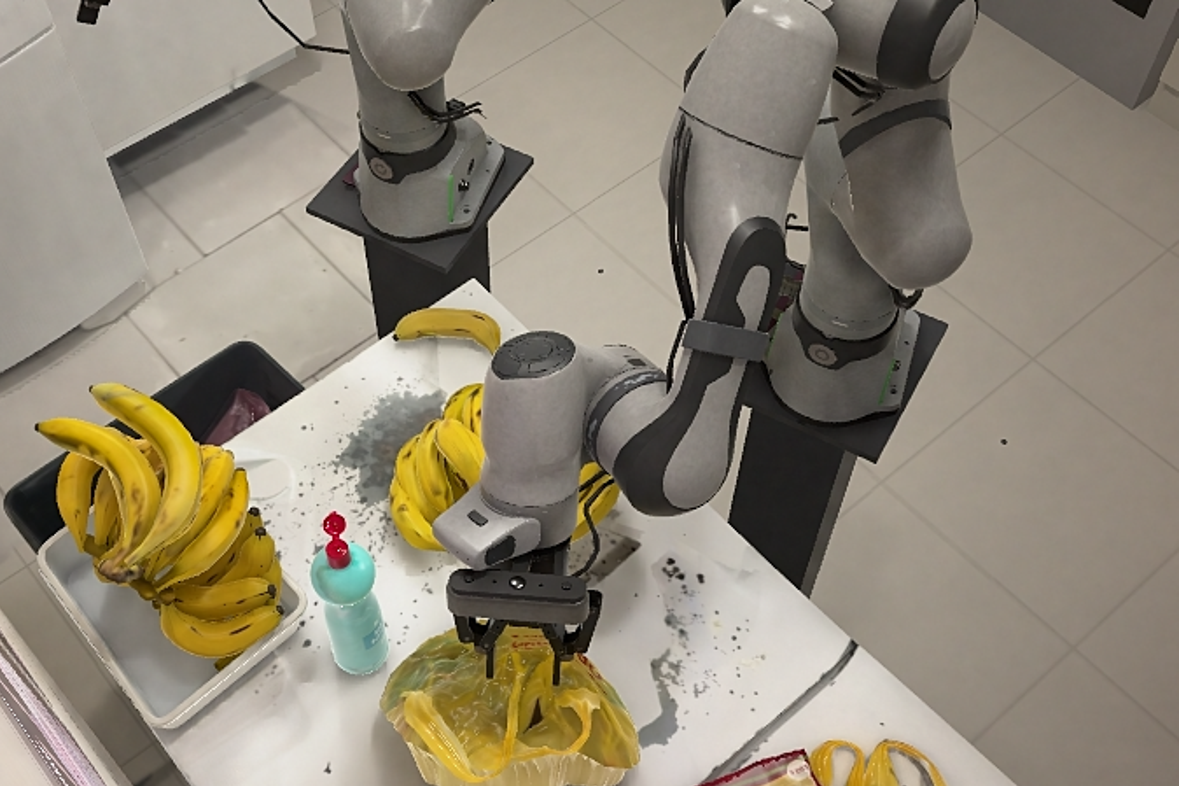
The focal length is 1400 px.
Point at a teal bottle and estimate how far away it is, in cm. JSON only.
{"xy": [354, 599], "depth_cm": 139.7}
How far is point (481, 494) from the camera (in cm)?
122.6
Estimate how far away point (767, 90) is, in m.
1.080
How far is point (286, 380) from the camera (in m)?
2.181
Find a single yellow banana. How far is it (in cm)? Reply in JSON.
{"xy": [452, 326], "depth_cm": 178.3}
